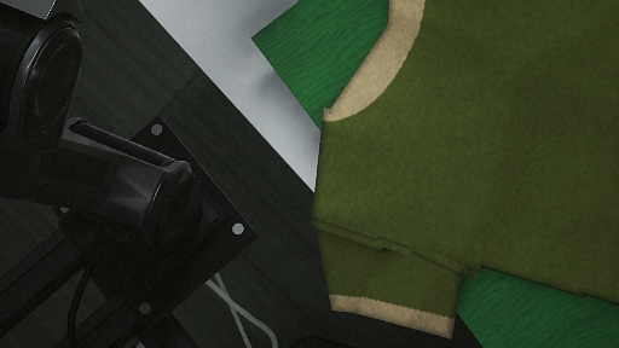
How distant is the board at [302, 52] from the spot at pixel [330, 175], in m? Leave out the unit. 0.10
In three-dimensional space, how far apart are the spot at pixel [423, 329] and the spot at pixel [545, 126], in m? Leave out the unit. 0.17
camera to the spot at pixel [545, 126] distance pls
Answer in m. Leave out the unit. 1.21
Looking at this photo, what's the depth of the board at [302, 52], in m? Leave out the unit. 1.26
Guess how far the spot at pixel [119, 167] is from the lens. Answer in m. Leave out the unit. 1.11
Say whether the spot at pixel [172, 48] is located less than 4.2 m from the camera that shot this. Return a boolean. True
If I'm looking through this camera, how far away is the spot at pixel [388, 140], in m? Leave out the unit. 1.23
